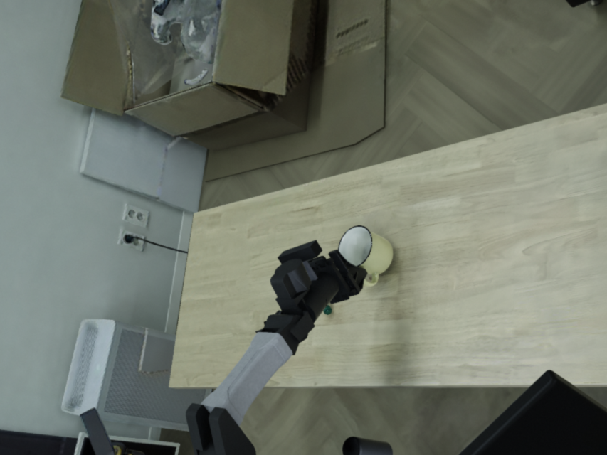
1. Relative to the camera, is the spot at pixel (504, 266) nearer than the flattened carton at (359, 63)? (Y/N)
Y
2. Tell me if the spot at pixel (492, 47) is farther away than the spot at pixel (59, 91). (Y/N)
N
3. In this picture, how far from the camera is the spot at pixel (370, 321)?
1.64 metres
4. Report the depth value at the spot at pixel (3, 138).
2.85 metres
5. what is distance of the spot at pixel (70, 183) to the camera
3.03 metres
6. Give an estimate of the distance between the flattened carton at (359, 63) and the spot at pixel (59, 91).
1.22 metres
